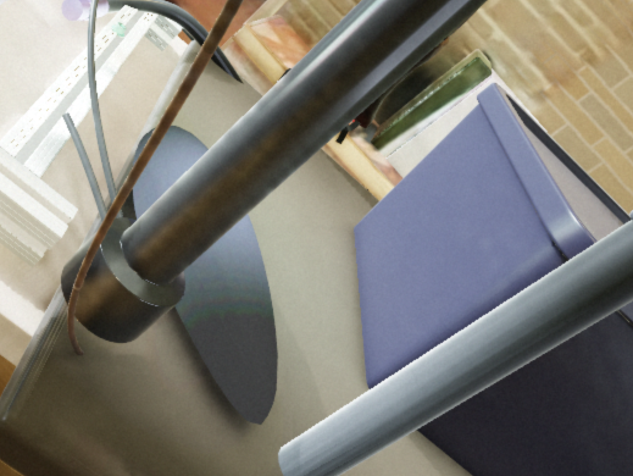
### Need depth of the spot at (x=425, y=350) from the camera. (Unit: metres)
0.641 metres

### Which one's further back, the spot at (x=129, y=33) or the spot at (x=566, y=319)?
the spot at (x=129, y=33)

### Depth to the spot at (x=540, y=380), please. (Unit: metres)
0.641 metres

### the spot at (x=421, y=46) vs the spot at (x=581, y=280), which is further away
the spot at (x=581, y=280)

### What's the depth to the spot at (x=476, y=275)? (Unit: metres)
0.633 metres

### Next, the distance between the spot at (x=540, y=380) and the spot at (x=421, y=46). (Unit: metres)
0.398 metres

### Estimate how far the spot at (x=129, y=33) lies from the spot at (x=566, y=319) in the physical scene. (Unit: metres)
0.525 metres

